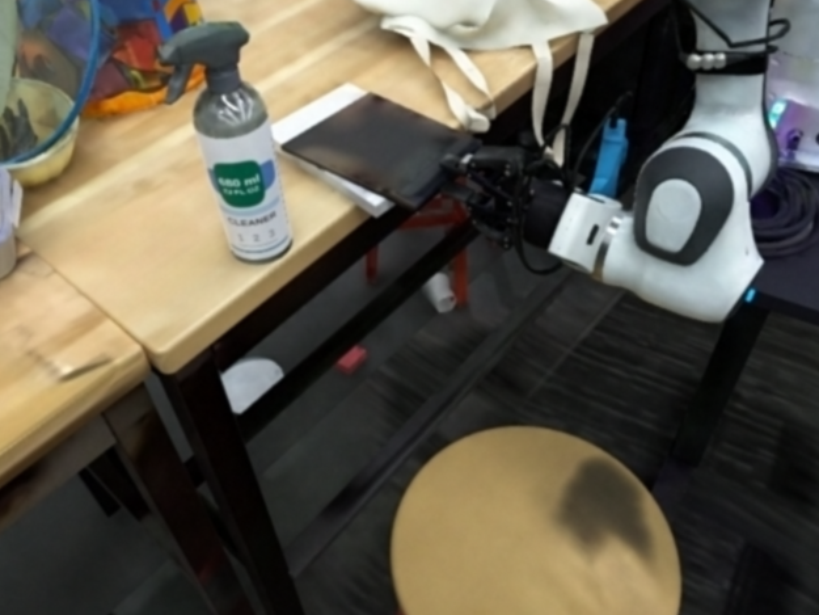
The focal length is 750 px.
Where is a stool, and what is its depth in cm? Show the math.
Location: (510, 581)
Endpoints: (393, 587), (681, 591)
Size in pixels = √((681 − 393)² + (591 − 587)²) = 288 px
Real size ≈ 32.9 cm
Depth = focal length × real size ÷ size in pixels = 750 × 32.9 ÷ 288 = 85.7 cm
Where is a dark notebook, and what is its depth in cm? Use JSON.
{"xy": [374, 130], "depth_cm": 93.9}
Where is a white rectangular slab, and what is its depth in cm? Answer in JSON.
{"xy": [357, 196], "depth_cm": 86.8}
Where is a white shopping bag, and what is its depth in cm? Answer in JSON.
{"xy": [460, 11], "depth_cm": 107.5}
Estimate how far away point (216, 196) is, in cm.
76.1
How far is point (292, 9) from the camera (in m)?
1.228
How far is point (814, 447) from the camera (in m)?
1.751
